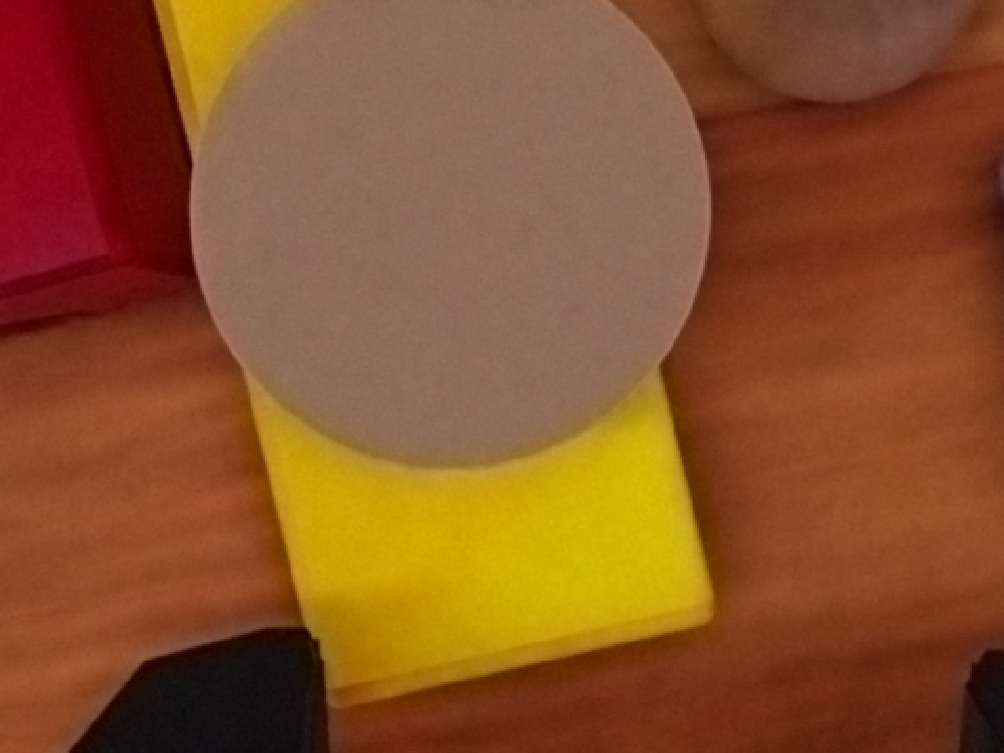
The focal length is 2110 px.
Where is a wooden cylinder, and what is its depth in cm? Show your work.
Position in the image: (460, 248)
Opposite edges: (190, 208), (710, 208)
Apparent size = 710 - 190 = 520 px
Real size ≈ 2.8 cm
Distance from the camera = focal length × real size / apparent size = 2110 × 2.8 / 520 = 11.4 cm
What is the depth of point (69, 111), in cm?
14.5
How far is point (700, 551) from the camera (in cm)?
14.6
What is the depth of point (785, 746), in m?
0.175
